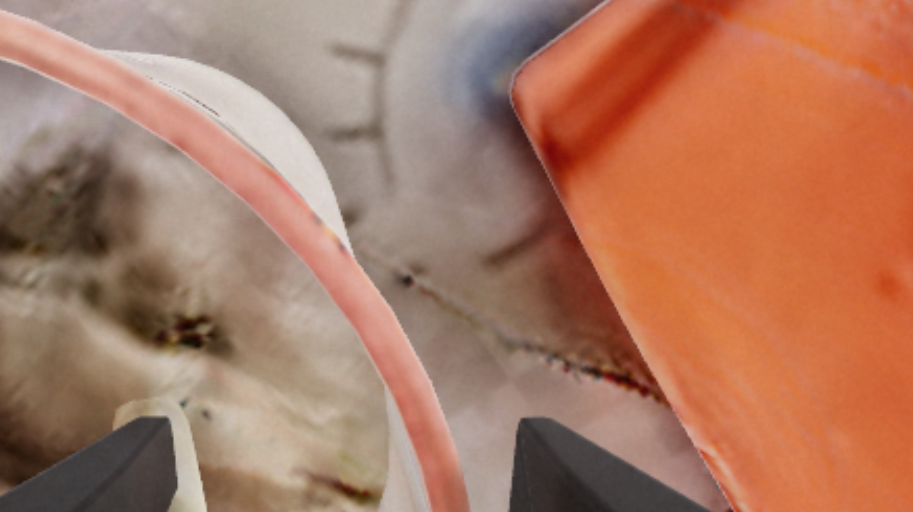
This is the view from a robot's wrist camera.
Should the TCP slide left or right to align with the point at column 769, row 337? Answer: right
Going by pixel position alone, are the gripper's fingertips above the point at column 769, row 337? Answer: no
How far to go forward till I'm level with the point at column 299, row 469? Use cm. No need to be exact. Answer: 2 cm
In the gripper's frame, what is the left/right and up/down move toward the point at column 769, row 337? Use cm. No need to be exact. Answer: 7 cm to the right, 2 cm down
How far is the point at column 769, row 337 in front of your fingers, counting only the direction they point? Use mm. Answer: 66 mm
